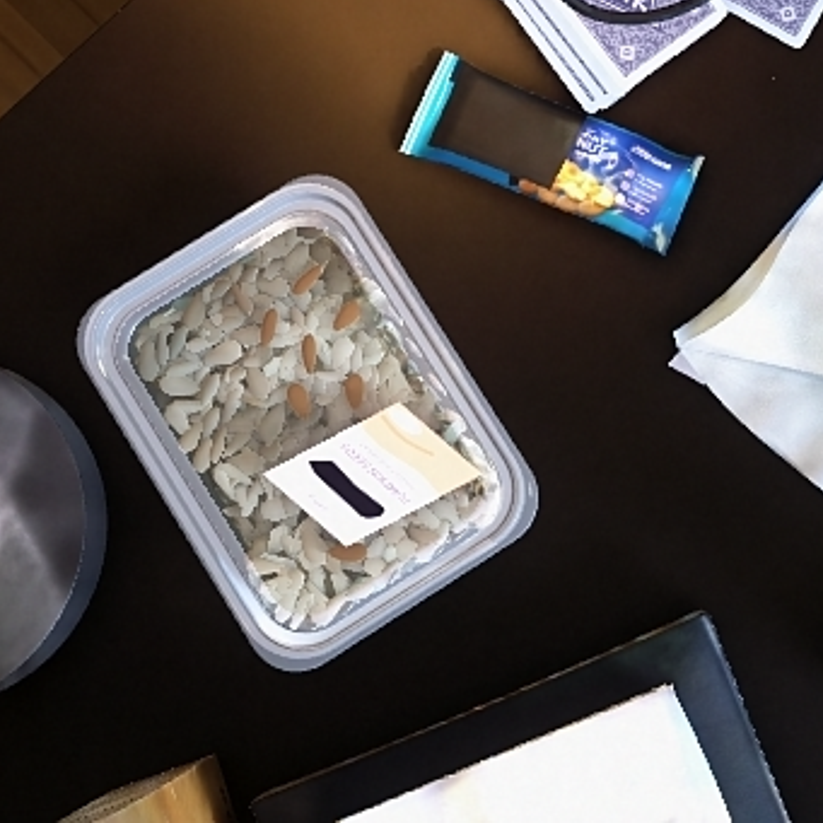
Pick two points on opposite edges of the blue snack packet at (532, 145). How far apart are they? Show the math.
Actual size ~ 13.1 cm
Edges: (422, 101), (685, 207)
Size in the image = sqrt((685 - 422)**2 + (207 - 101)**2) = 284 px
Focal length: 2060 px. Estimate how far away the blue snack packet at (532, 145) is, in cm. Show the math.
Distance = focal length * actual size / size in the image = 2060 * 13.1 / 284 = 95.0 cm
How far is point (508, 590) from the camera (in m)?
0.928
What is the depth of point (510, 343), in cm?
94.6
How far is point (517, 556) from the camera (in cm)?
93.1
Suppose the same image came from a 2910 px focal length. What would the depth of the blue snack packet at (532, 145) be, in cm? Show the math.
Distance = focal length * actual size / size in the image = 2910 * 13.1 / 284 = 134.2 cm
